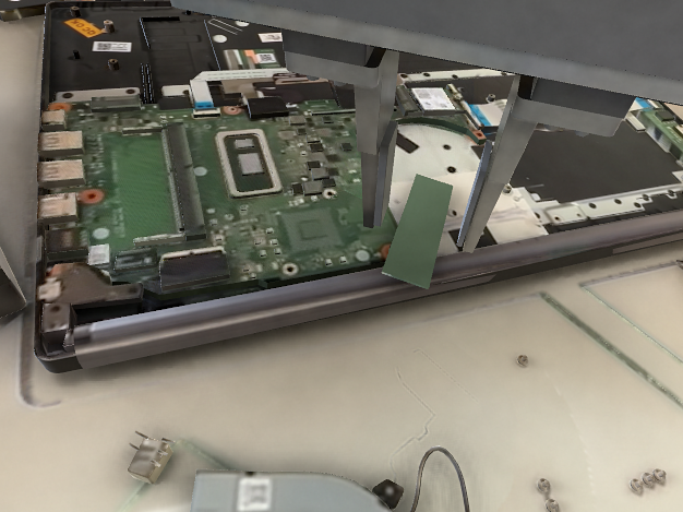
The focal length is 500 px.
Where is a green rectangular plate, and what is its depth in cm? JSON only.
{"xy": [408, 265], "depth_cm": 20.4}
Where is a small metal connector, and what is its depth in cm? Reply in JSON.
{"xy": [151, 467], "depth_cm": 15.9}
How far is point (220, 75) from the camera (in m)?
0.281
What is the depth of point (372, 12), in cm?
11.8
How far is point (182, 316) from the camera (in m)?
0.181
